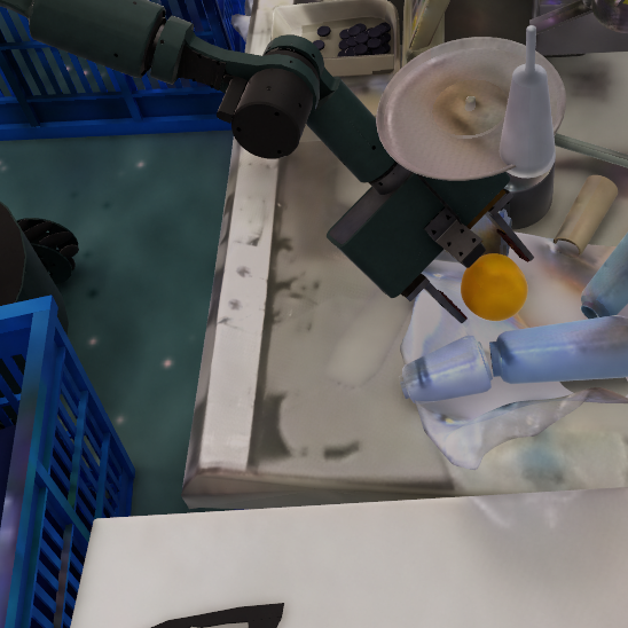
Need depth of the cardboard core located at (x=599, y=203) from the camera. (Unit: centimetres) Answer in a sentence. Answer: I'd estimate 101.2 centimetres.
I want to know how far the orange located at (x=491, y=284) is from the surface at (x=169, y=283). (Unit: centimetres) Answer in a sentence. Answer: That's roughly 113.2 centimetres.
In this image, is the orange located at (x=491, y=284) over 70 centimetres away from the camera? (yes/no) Answer: Yes.
What's the distance from my viewpoint to the pale blue tapered cylinder located at (x=437, y=379) in centimetres? Answer in a sentence. Answer: The camera is 92.4 centimetres from the pale blue tapered cylinder located at (x=437, y=379).
Need depth of the surface at (x=199, y=241) from the camera. (Unit: centimetres) Tell me briefly. Answer: Approximately 203.9 centimetres.
How much distance separates the camera from the blue crate located at (x=114, y=107) in centimetres? Tell me briefly. Answer: Approximately 217.0 centimetres.
what is distance of the surface at (x=100, y=594) to the camera
(Unit: centimetres) Tell me briefly. Answer: Approximately 87.4 centimetres.
The surface at (x=414, y=464): less than 62 centimetres from camera? (yes/no) Answer: No.
